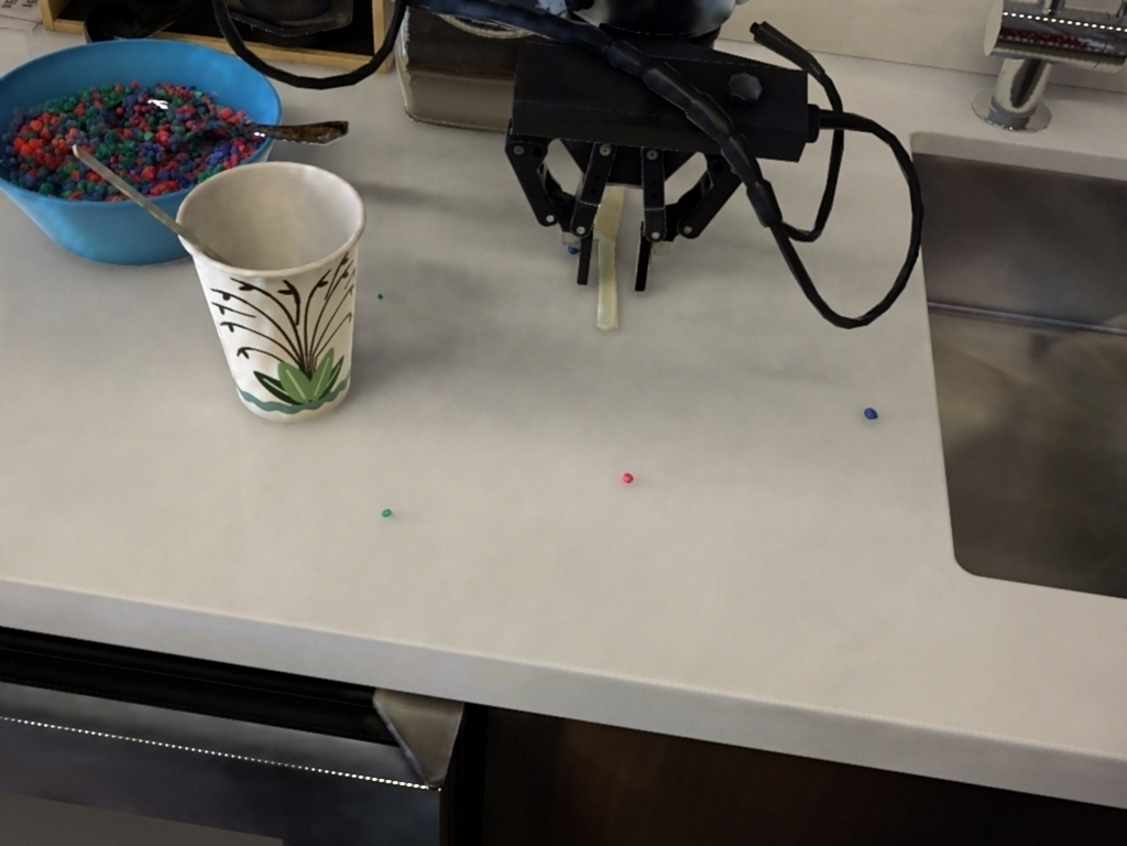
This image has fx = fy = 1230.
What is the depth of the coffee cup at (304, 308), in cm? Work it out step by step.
Actual size ~ 12.9 cm
Edge pixels: (250, 164), (340, 401)
Size in the image = sqrt((340 - 250)**2 + (401 - 164)**2) = 254 px
Distance from the camera = focal length * actual size / size in the image = 1230 * 12.9 / 254 = 62.5 cm
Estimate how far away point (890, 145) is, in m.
0.58
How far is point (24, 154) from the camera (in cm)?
72.7
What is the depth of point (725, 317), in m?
0.73
